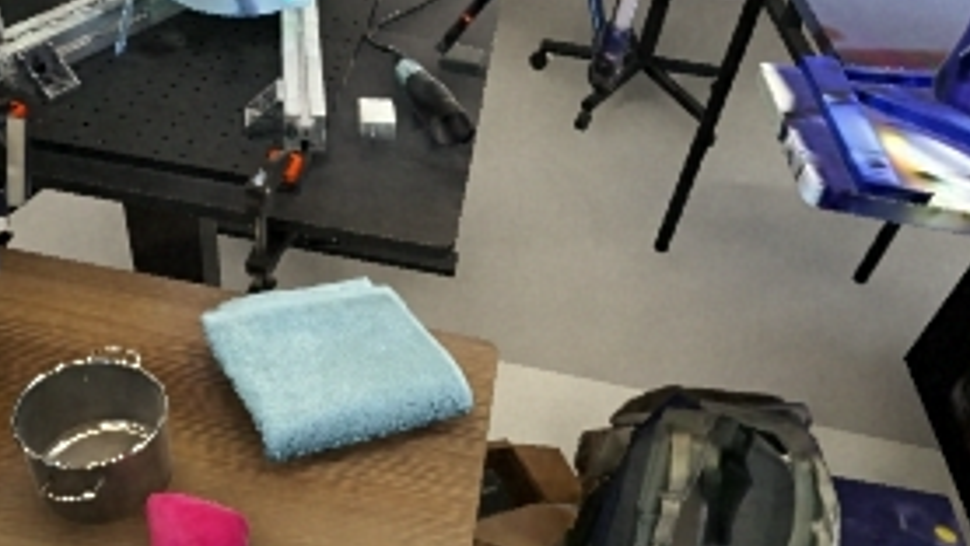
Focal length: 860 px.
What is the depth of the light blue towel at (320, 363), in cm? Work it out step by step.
Actual size ≈ 16.8 cm
Opposite edges: (234, 386), (430, 335)
Apparent size = √((430 - 234)² + (386 - 335)²) = 203 px
Depth = focal length × actual size / apparent size = 860 × 16.8 / 203 = 71.2 cm
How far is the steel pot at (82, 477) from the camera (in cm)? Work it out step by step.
Actual size ≈ 11.4 cm
Opposite edges: (68, 364), (132, 515)
Apparent size = √((132 - 68)² + (515 - 364)²) = 164 px
Depth = focal length × actual size / apparent size = 860 × 11.4 / 164 = 59.8 cm
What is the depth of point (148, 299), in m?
0.74
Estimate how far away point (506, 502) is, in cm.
133.7
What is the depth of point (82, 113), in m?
0.84
